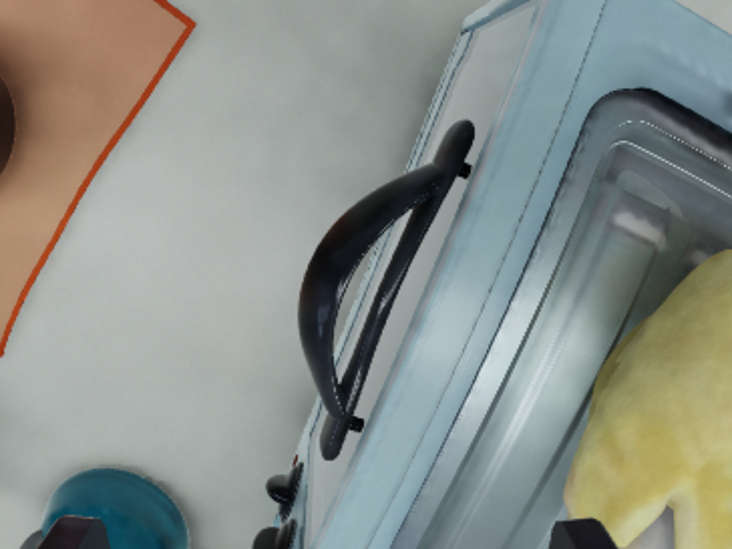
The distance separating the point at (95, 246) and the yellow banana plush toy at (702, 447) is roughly 37.2 cm.
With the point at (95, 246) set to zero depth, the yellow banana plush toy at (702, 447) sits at -23.3 cm.
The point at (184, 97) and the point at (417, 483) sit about 27.8 cm from each other.
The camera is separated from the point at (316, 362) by 22.6 cm.
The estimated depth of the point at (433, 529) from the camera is 23.9 cm.
